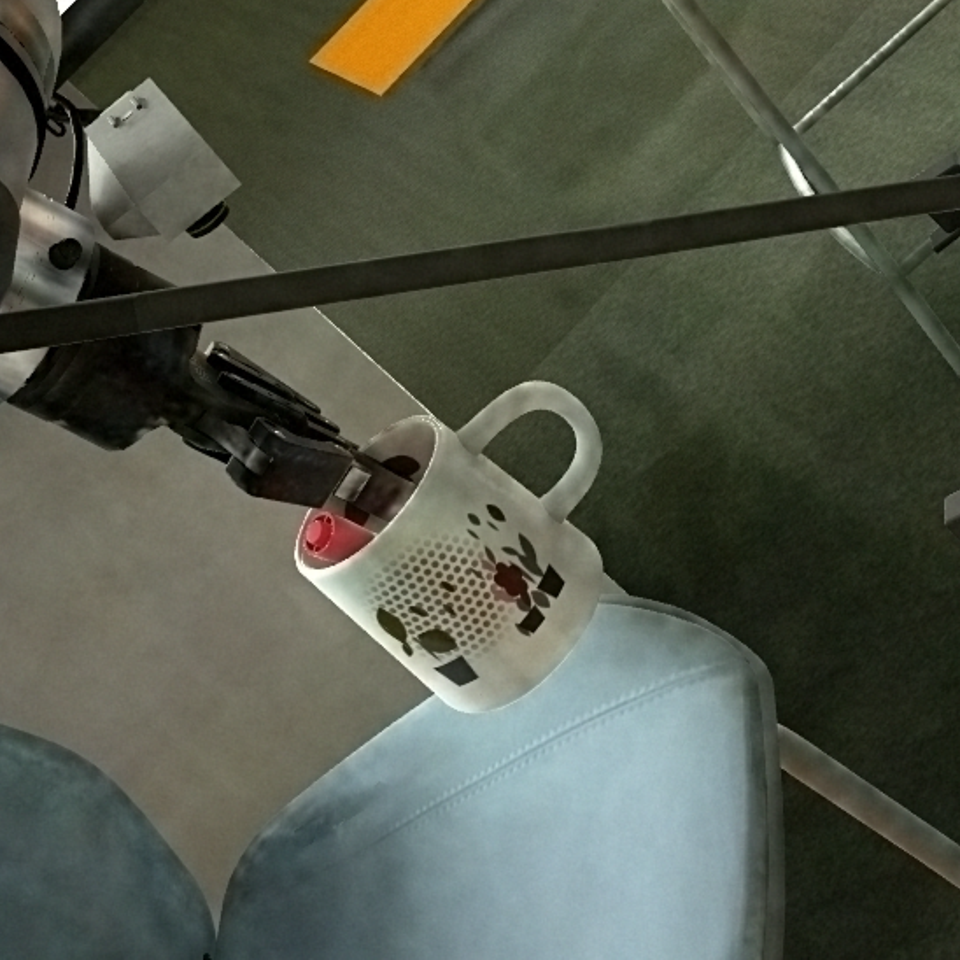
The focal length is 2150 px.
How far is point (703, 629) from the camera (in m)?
1.124
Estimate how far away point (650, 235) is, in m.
0.222
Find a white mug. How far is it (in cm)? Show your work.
Location: (521, 575)
Opposite edges: (381, 644), (588, 413)
Size in pixels = sqrt((588 - 381)^2 + (644 - 413)^2) = 310 px
Physical size: about 13.4 cm
Distance from the camera = focal length * physical size / size in pixels = 2150 * 13.4 / 310 = 92.9 cm
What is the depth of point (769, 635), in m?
2.207
